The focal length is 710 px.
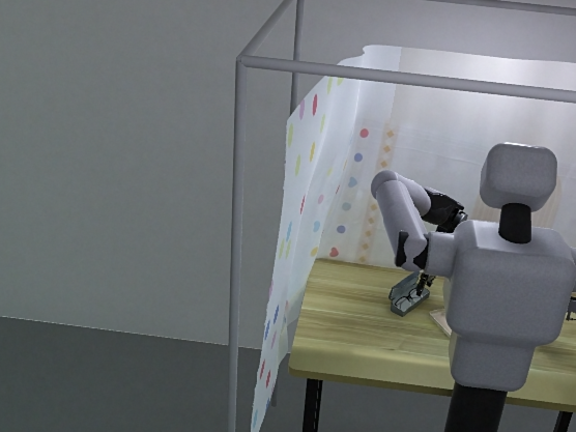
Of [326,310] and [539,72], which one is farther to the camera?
[326,310]

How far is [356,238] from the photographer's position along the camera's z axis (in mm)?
2391

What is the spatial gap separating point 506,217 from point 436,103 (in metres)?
0.672

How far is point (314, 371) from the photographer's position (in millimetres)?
1925

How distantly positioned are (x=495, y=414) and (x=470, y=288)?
40.4 centimetres

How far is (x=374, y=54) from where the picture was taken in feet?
6.723

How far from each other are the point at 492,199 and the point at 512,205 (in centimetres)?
4.4

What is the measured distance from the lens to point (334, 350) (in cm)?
200.9

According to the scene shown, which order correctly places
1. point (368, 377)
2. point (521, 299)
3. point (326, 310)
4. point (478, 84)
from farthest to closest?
point (326, 310) → point (368, 377) → point (521, 299) → point (478, 84)

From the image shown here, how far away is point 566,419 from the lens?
2493 millimetres

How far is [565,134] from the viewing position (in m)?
2.108

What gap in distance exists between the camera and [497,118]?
209.0 cm

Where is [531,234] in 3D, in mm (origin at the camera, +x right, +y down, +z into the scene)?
(547, 42, 1560)

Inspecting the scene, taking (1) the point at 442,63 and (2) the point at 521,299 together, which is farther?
(1) the point at 442,63

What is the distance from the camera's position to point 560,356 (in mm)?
2036

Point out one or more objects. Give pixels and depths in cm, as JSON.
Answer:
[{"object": "grey glasses case", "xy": [395, 292], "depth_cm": 221.2}, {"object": "spotted booth curtain", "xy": [308, 155], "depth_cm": 170.0}]

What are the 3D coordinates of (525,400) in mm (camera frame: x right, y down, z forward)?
(637, 495, 1869)

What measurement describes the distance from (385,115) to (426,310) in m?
0.622
